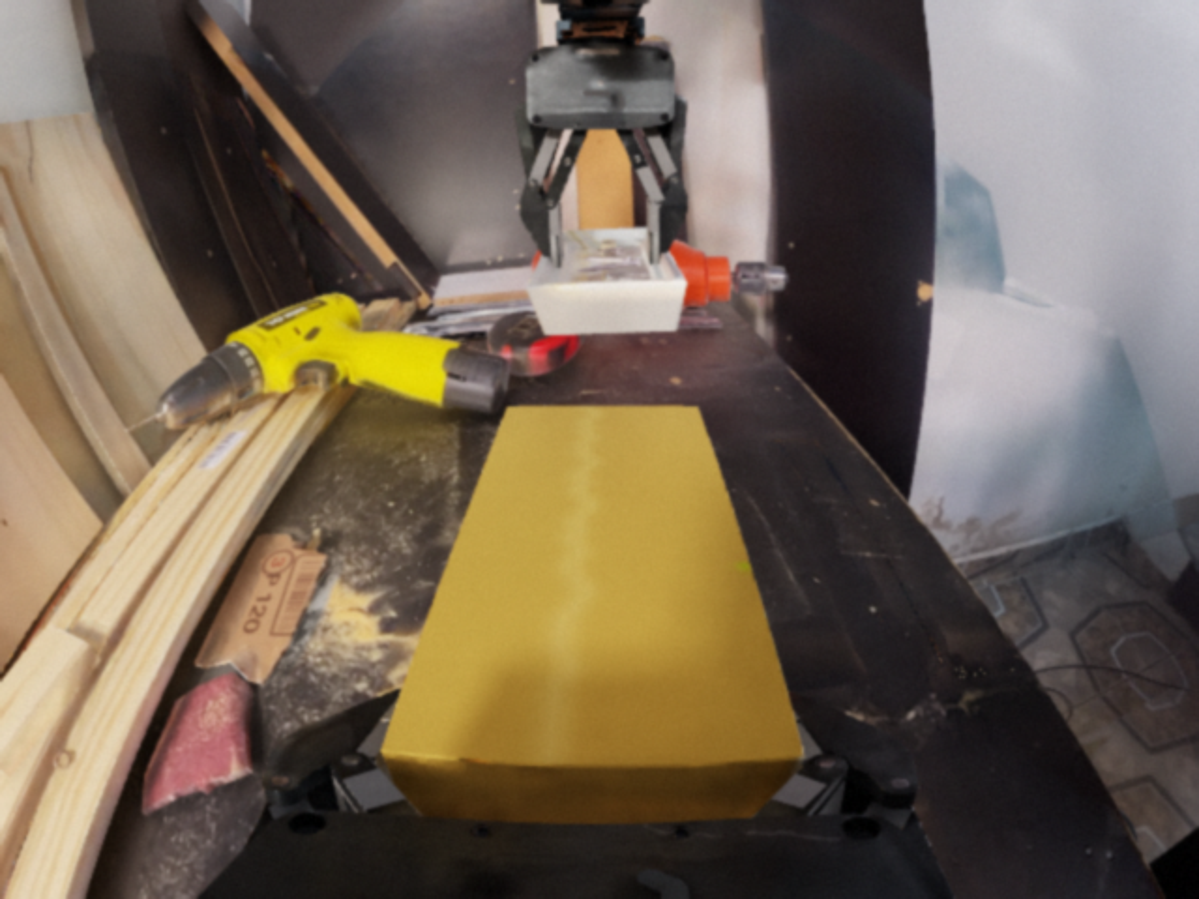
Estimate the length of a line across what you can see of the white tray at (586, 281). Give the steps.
Actual size ≈ 7.7 cm
Edge pixels: (528, 283), (683, 278)
Size in pixels = sqrt((683 - 528)^2 + (283 - 278)^2) = 155 px
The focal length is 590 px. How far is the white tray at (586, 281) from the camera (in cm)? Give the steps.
Distance from the camera = focal length * actual size / size in pixels = 590 * 7.7 / 155 = 29.3 cm
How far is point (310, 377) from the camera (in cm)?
35.4
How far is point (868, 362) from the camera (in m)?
0.75
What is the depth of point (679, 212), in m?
0.32
